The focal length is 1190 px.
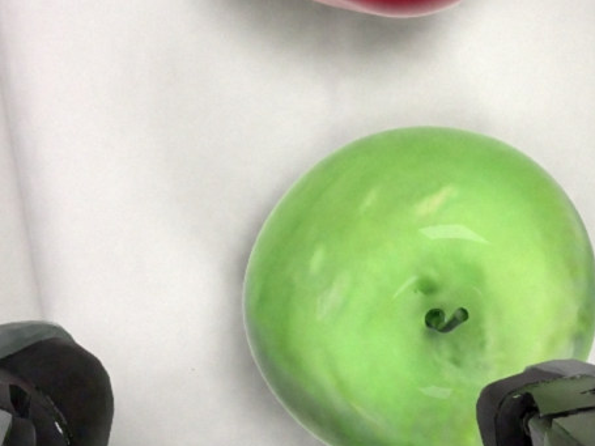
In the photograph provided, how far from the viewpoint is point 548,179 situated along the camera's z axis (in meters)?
0.272

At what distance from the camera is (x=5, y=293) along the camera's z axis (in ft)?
0.988

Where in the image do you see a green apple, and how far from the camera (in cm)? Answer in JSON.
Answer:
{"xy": [464, 223], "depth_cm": 25.5}

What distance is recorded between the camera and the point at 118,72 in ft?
1.037

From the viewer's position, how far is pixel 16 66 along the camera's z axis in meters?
0.315

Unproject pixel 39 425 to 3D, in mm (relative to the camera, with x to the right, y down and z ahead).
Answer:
(-37, 29, 169)

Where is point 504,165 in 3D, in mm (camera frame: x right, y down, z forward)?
(46, -13, 266)

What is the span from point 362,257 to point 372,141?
3.3 centimetres

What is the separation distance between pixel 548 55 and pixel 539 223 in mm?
73

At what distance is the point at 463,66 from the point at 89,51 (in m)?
0.099

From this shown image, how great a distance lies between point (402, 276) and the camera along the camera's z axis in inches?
10.07

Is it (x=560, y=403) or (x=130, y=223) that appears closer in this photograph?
(x=560, y=403)

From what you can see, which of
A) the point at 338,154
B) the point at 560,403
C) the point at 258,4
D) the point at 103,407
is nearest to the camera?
the point at 560,403

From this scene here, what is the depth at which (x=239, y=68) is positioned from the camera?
316 mm

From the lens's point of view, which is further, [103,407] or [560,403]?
[103,407]

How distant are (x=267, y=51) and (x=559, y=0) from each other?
7.8 centimetres

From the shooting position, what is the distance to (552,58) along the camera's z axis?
1.038ft

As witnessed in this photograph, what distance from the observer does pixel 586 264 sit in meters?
0.266
